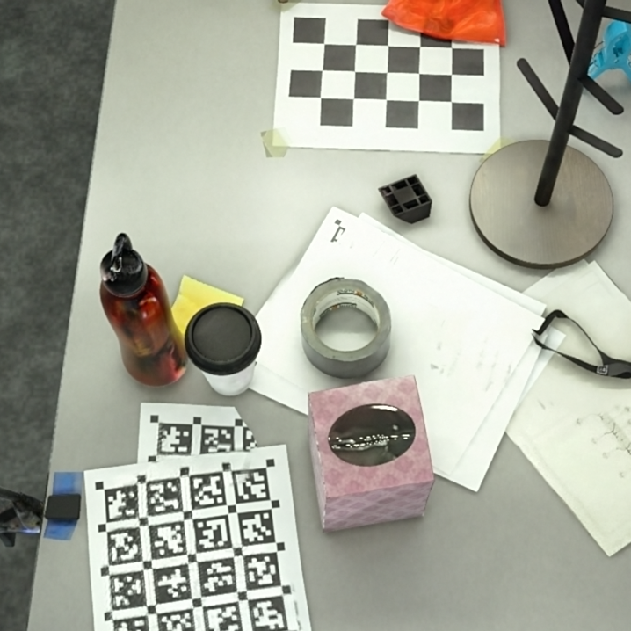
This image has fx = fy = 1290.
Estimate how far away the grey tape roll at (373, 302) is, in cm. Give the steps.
True span ≈ 11.2 cm
Edges: (345, 278), (345, 378)
Span in pixels = 378 − 278 = 100 px
Distance from the camera = focal length × true span / span in pixels = 1290 × 11.2 / 100 = 144.5 cm
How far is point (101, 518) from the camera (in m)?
1.399
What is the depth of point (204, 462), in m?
1.423
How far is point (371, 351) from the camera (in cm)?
141.9
